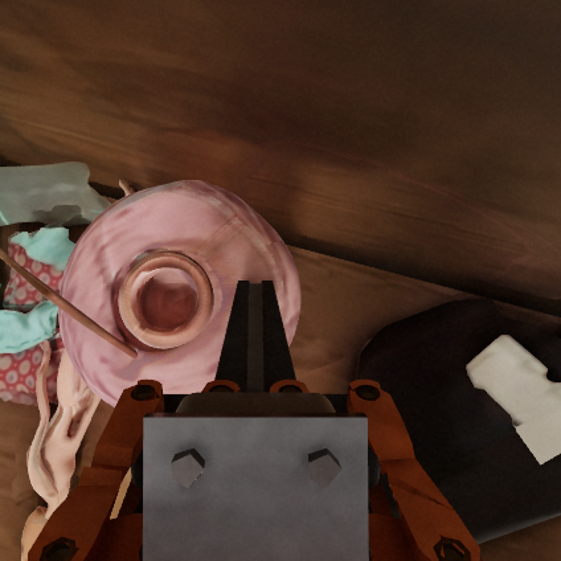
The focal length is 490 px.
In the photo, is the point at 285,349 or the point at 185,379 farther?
the point at 185,379

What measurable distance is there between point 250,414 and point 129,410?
65mm

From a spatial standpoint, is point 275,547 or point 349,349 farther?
point 349,349

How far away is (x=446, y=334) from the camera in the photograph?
0.38m

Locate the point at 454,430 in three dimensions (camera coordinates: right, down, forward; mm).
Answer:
(117, 101, 351)

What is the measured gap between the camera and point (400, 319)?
1.300ft

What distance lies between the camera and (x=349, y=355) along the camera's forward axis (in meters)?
0.39

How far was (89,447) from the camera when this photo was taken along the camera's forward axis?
1.212ft

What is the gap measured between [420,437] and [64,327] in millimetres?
249

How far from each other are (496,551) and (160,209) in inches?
13.45

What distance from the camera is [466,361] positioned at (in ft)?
1.20

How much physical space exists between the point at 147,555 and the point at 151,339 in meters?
0.14

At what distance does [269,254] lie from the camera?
215 mm

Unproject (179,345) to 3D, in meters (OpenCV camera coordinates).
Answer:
(-0.042, 0.027, 0.206)

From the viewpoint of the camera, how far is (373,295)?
398mm

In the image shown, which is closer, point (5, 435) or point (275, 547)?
point (275, 547)

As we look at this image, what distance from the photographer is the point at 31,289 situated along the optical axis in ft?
1.21

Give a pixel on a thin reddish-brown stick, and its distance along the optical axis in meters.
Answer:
(27, 277), 0.168 meters
